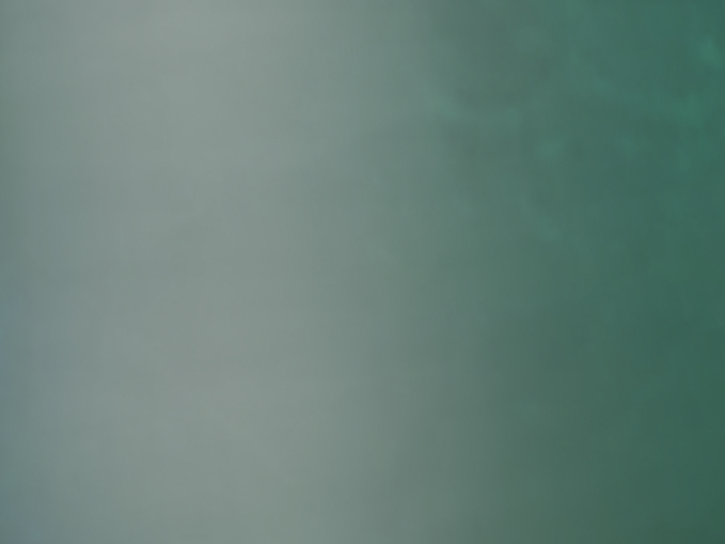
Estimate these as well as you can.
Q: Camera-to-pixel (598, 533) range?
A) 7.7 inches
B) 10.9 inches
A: A
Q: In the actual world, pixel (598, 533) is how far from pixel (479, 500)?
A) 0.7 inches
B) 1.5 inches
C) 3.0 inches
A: A
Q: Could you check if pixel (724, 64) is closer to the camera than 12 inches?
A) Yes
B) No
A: A
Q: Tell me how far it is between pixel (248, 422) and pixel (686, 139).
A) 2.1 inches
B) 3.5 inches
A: B
